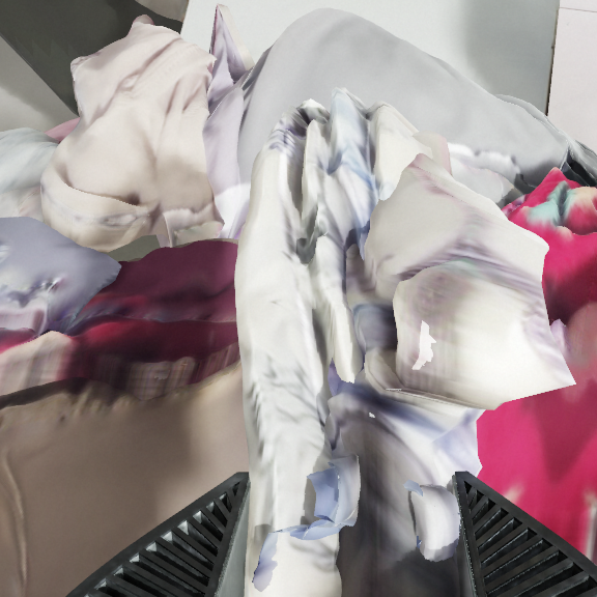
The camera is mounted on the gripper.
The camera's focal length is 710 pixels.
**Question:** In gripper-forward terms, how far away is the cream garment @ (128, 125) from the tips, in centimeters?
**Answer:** Roughly 22.9 centimetres.

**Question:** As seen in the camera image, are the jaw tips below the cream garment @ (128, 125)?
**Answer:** Yes.

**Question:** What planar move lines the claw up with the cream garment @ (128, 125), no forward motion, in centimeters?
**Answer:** Translate 11.5 centimetres to the left and 5.4 centimetres up.

